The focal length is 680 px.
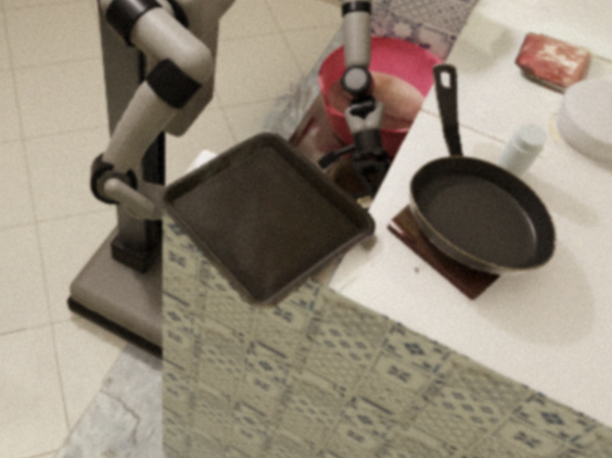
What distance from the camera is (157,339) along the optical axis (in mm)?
2005

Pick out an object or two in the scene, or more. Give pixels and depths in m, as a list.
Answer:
- dark baking tray [295, 225]: 1.029 m
- round lidded dish [581, 143]: 1.201 m
- black frying pan [453, 202]: 1.063 m
- jar [511, 162]: 1.121 m

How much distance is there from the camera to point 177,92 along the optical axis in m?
1.153

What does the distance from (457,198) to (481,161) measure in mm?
72

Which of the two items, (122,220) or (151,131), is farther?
(122,220)

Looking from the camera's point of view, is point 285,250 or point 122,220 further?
point 122,220

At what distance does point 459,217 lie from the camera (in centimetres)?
104.8

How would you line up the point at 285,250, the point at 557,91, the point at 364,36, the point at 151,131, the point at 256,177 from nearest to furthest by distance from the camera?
1. the point at 285,250
2. the point at 256,177
3. the point at 151,131
4. the point at 557,91
5. the point at 364,36

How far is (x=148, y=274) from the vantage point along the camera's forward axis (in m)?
2.093

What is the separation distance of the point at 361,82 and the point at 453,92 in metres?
0.347

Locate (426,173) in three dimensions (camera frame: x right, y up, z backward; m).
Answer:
(0.181, 0.086, -1.068)

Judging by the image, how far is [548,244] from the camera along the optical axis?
3.339 feet

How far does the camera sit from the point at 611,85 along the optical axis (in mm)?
1243

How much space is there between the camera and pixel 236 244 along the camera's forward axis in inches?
38.94

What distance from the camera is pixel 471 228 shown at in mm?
1040

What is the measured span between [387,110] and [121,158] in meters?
0.755

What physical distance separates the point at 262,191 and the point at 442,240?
27.8cm

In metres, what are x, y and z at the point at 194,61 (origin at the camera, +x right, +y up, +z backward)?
(-0.191, 0.287, -1.137)
